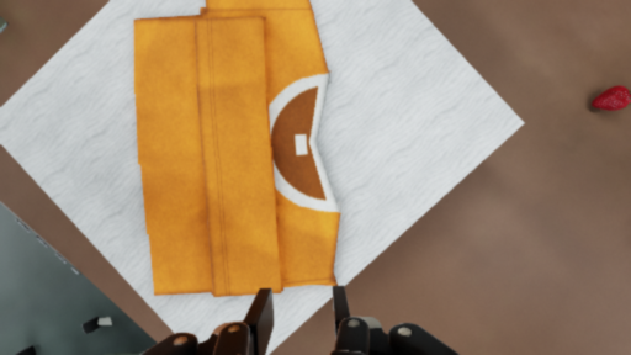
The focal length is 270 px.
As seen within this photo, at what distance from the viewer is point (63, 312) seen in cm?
115.1

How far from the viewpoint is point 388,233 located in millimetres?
295

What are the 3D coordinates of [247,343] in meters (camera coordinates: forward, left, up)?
(0.098, 0.025, -0.061)

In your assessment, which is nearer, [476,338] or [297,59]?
[297,59]

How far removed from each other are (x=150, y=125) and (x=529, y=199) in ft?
1.67

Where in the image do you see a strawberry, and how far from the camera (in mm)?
(622,100), 353 mm

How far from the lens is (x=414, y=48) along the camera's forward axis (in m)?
0.29

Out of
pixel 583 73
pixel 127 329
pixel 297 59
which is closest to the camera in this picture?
pixel 297 59

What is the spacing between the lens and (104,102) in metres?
0.30

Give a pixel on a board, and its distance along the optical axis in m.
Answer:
(412, 152), 0.293 m

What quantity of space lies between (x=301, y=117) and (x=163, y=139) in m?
0.15

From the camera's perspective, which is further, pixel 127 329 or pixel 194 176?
pixel 127 329

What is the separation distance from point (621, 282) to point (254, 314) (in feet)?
1.81

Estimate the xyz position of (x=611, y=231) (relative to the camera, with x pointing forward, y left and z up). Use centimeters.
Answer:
(38.6, -43.1, -7.8)

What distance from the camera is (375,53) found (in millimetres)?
292

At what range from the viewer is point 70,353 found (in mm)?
1153

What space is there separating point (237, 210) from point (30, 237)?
4.784 ft

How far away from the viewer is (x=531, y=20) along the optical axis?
383mm

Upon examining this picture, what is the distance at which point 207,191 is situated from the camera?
284mm
